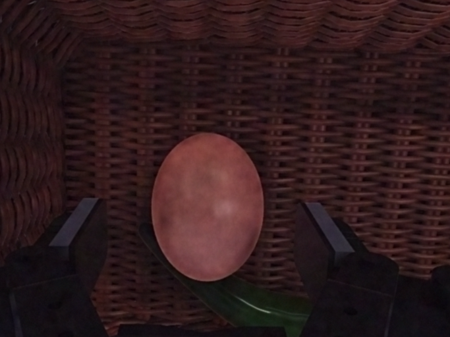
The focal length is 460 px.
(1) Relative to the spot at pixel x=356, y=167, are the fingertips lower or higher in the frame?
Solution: lower
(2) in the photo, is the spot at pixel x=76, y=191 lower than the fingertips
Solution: no
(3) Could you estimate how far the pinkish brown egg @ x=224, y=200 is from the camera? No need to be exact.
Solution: 16cm
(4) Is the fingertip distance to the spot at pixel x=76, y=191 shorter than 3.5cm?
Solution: no
